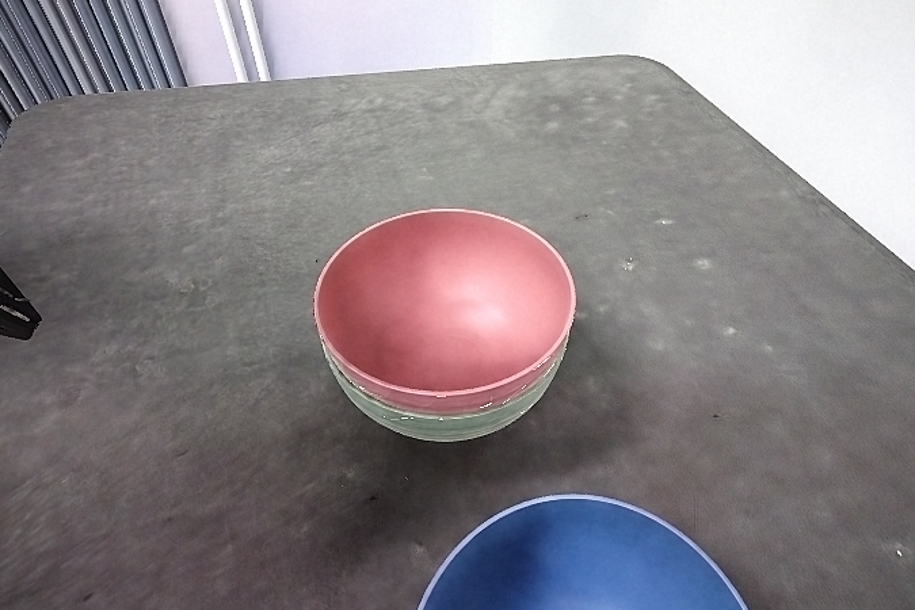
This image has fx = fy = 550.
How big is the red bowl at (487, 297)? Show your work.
True size: about 14.6 cm
Opposite edges: (313, 311), (574, 311)
Size in pixels = 574 - 313 = 261 px
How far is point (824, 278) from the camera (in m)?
0.495
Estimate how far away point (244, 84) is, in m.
0.636
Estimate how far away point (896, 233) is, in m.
0.527
